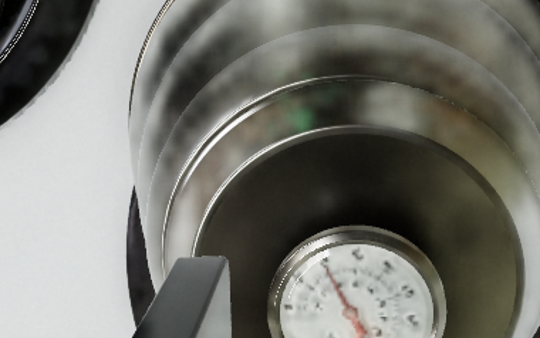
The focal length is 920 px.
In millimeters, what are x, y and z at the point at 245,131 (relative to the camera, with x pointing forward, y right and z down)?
(193, -5, -8)

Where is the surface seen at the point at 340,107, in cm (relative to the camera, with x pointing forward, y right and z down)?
(18.7, 1.4, -1.3)

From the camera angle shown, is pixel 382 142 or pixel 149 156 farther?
pixel 149 156

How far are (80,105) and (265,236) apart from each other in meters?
0.138

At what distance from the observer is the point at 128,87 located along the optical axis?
1.011 feet

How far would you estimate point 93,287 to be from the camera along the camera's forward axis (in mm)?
333

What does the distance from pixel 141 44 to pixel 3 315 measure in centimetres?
11.2

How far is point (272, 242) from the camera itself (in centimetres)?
19.3

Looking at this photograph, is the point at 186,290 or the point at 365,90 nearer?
the point at 186,290

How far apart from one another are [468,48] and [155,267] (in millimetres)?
87

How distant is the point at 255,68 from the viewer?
0.200 meters

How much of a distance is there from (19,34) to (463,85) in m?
0.161

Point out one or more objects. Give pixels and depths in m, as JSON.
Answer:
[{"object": "silver gooseneck kettle", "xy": [229, 47], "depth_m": 0.219}]

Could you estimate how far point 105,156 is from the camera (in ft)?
1.039

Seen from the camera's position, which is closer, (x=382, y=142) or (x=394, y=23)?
(x=382, y=142)

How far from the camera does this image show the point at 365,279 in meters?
0.178

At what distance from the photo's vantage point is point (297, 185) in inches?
7.43

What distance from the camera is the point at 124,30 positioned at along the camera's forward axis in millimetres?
302
